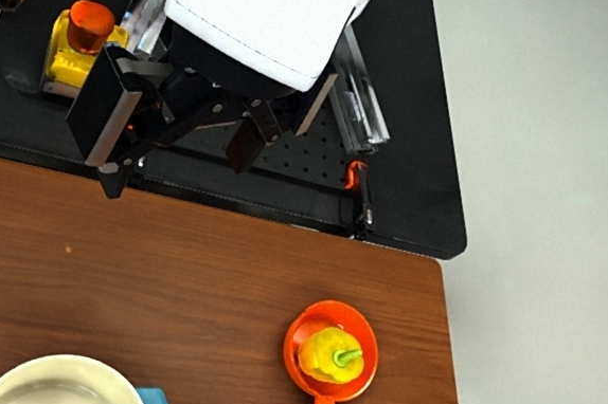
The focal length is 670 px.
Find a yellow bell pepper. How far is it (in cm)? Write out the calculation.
Position in the image: (341, 366)
Edge pixels: (304, 371), (358, 344)
Apparent span = sqrt((358 - 304)**2 + (371 - 344)**2) = 60 px
Physical span ~ 5.3 cm
Depth = focal length * physical span / apparent span = 670 * 5.3 / 60 = 59.2 cm
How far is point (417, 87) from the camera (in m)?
0.953
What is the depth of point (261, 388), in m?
0.581
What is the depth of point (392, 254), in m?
0.723
